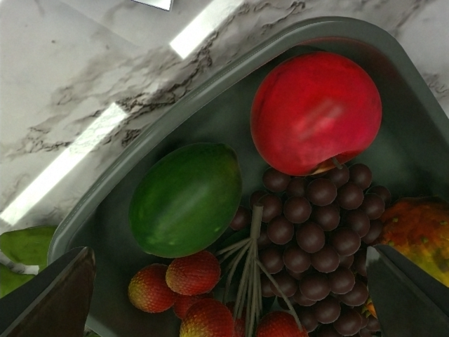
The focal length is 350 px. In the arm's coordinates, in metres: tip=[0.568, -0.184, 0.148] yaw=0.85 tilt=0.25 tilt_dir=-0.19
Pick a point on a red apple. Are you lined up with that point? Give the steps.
Red apple: pixel (288, 129)
Going straight down, the gripper lands at: (207, 184)
Error right in the picture ≈ 0.043 m
Error up in the picture ≈ 0.036 m
Picture right, in the arm's axes = (cos(yaw), sin(yaw)) = (cos(0.85), sin(0.85)) = (0.660, 0.751)
Picture up, in the arm's axes = (-sin(yaw), cos(yaw)) = (-0.751, 0.660)
Move = error right * picture right + error up * picture up = 0.043 * (0.660, 0.751) + 0.036 * (-0.751, 0.660) = (0.001, 0.056) m
New position = tip + move = (0.568, -0.184) + (0.001, 0.056) = (0.569, -0.128) m
Distance to move = sqrt(0.001^2 + 0.056^2) = 0.056 m
Lined up (within 0.02 m)? 0.056 >= 0.02, so no
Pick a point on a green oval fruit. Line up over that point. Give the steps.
Green oval fruit: pixel (191, 222)
Going straight down, the gripper lands at: (207, 184)
Error right in the picture ≈ -0.010 m
Error up in the picture ≈ -0.021 m
Picture right, in the arm's axes = (cos(yaw), sin(yaw)) = (cos(0.85), sin(0.85)) = (0.660, 0.751)
Picture up, in the arm's axes = (-sin(yaw), cos(yaw)) = (-0.751, 0.660)
Move = error right * picture right + error up * picture up = -0.010 * (0.660, 0.751) + (-0.021) * (-0.751, 0.660) = (0.009, -0.021) m
New position = tip + move = (0.568, -0.184) + (0.009, -0.021) = (0.577, -0.205) m
Distance to move = sqrt(0.009^2 + (-0.021)^2) = 0.023 m
Lined up before the move (within 0.02 m)? 0.023 >= 0.02, so no
